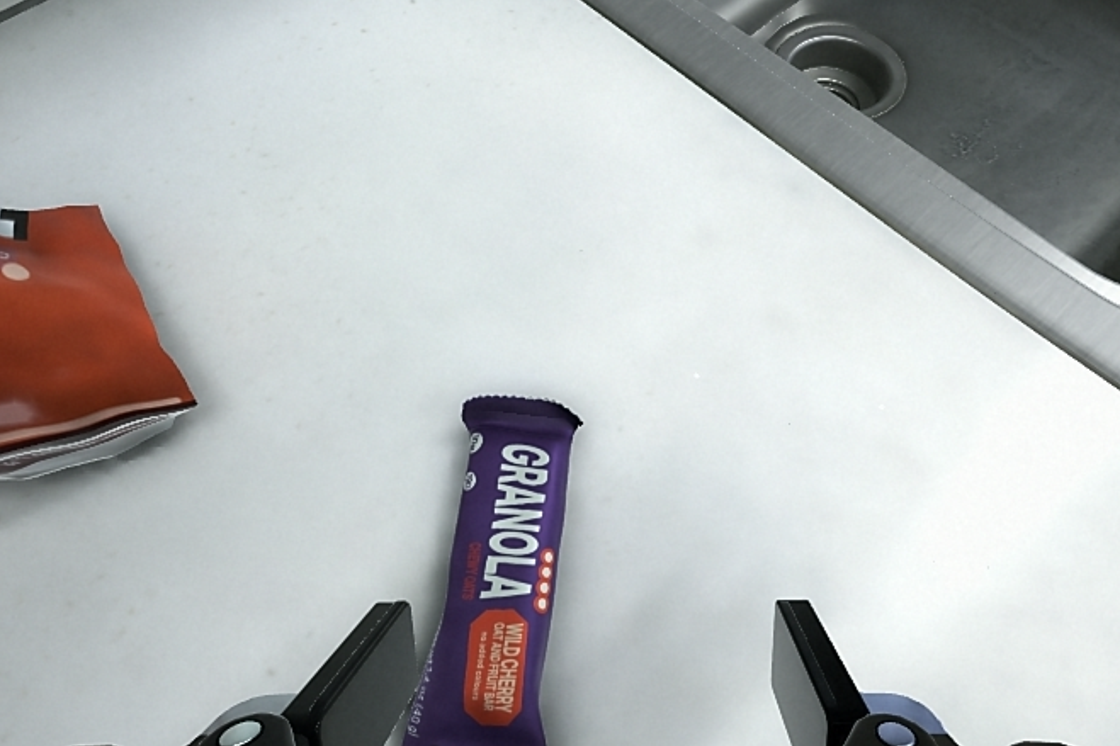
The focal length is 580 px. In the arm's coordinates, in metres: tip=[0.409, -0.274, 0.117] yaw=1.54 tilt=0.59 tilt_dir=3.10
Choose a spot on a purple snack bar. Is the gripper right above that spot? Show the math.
Purple snack bar: at (456, 733)
Spot straight below the gripper: (611, 627)
Offset right in the image ≈ -0.049 m
Offset up in the image ≈ -0.033 m
Image right, in the arm's axes = (cos(yaw), sin(yaw)) = (cos(1.54), sin(1.54)) = (0.031, 1.000)
Image up, in the arm's axes = (-sin(yaw), cos(yaw)) = (-1.000, 0.031)
Move = offset right × image right + offset up × image up = -0.049 × (0.031, 1.000) + (-0.033) × (-1.000, 0.031) = (0.031, -0.050) m
Target = tip + move = (0.409, -0.274) + (0.031, -0.050) = (0.440, -0.324) m
Length of the move = √(0.031² + (-0.050)²) = 0.059 m
Lined up (within 0.02 m)? 0.059 ≥ 0.02, so no
